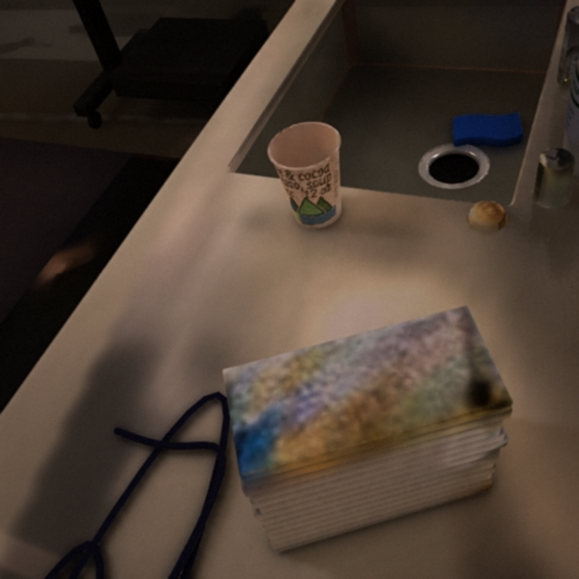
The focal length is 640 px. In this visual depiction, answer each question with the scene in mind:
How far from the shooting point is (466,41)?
1217mm

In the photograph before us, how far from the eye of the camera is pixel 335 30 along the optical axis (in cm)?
123.2

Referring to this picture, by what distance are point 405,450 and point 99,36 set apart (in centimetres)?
253.4

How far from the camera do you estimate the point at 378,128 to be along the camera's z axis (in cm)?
120.3

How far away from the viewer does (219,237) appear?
84.8 centimetres

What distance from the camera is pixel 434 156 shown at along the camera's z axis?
112.9 cm

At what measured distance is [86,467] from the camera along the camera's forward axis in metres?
0.666

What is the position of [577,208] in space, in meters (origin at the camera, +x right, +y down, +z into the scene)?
(0.345, -0.097, 0.761)

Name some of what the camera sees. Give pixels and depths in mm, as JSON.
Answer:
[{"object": "paper cup", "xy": [315, 180], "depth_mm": 750}, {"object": "blue sponge", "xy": [470, 133], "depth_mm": 1120}]

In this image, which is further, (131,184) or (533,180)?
(131,184)

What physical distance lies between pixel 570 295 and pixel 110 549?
53.8 centimetres

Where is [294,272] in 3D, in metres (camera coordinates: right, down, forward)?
(0.006, -0.021, 0.783)

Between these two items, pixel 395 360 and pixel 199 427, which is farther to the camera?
pixel 199 427

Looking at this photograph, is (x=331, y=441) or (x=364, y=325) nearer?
(x=331, y=441)

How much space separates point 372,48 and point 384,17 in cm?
7.5

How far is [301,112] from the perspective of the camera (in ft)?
3.806

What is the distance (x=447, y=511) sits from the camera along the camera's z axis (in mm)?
568

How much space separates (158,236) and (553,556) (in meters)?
0.604
